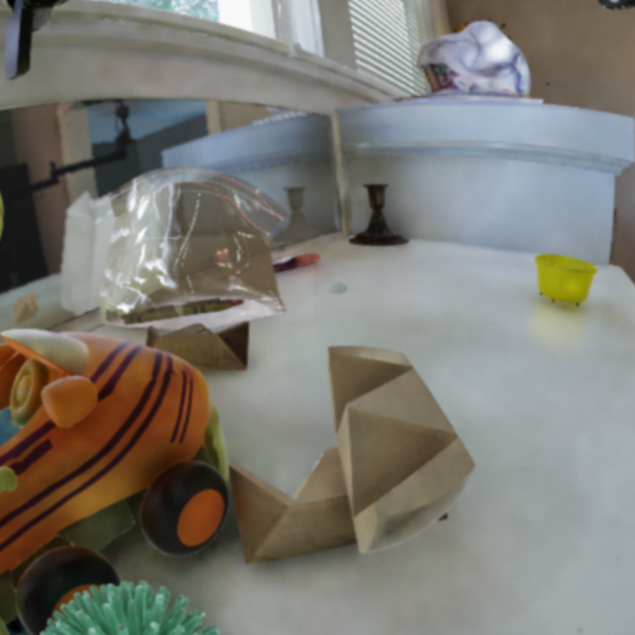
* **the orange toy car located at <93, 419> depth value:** 8 centimeters
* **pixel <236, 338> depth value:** 22 centimeters
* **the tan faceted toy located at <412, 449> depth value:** 9 centimeters
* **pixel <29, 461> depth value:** 7 centimeters
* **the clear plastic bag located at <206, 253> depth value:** 27 centimeters
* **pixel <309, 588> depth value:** 9 centimeters
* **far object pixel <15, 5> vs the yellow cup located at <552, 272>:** the yellow cup located at <552, 272>
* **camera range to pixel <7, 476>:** 7 centimeters
